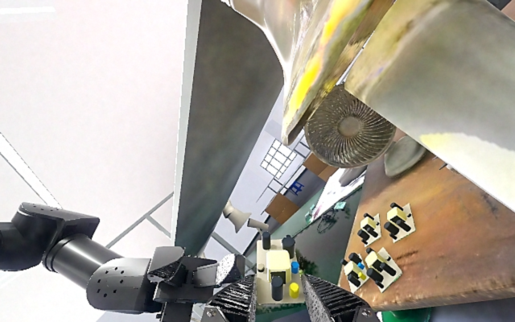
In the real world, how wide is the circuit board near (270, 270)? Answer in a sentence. In reality, the circuit board near (270, 270) is 1.3 inches wide.
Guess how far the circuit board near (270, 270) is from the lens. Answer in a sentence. Measured from the camera, the circuit board near (270, 270) is 6.0 inches away.
